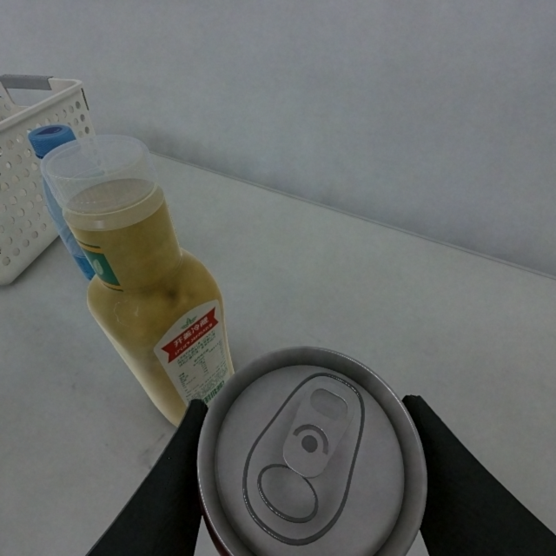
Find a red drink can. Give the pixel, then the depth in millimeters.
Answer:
(273,490), 71 millimeters

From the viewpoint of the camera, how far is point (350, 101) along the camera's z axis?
351 mm

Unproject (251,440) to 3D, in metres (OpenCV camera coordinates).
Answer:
(-0.007, 0.041, 0.078)

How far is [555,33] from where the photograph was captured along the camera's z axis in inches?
9.62

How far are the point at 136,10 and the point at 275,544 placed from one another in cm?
57.2

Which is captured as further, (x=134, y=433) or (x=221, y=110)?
(x=221, y=110)

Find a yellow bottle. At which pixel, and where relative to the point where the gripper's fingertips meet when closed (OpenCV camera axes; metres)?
(150, 333), offset (-0.070, -0.020, 0.055)

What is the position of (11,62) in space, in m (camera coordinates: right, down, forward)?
(-0.535, -0.433, 0.629)

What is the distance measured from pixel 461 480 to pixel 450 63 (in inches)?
13.66

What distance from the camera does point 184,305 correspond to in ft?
0.53

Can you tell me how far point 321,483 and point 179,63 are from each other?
0.52 meters

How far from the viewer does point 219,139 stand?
0.48m

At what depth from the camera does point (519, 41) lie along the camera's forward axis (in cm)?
25.7

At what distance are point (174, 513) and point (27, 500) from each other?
23.0 centimetres

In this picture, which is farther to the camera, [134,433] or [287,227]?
[287,227]

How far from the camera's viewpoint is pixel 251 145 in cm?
45.7

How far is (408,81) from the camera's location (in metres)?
0.31

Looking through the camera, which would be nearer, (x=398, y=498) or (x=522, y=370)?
(x=398, y=498)

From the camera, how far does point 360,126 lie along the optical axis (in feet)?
1.19
